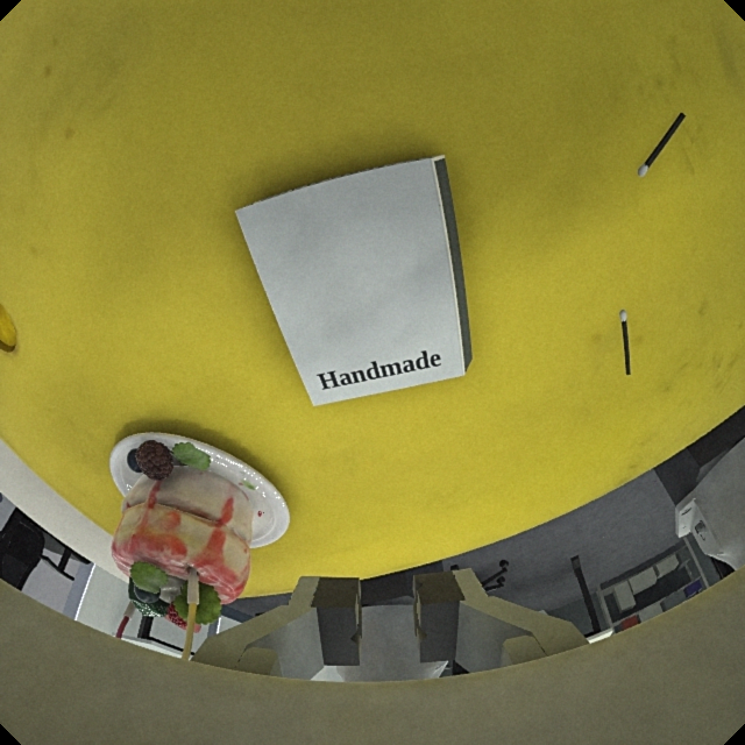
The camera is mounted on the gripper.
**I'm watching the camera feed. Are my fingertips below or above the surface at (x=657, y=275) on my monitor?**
below

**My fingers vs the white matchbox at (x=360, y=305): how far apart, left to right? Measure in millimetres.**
left: 9

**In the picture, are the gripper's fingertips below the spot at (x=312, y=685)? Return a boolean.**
false

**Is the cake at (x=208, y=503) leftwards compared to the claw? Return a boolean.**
true

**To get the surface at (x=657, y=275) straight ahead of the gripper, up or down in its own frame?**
up

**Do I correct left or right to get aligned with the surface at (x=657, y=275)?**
right

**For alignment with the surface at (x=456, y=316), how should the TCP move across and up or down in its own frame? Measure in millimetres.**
right: 27 and up: 82

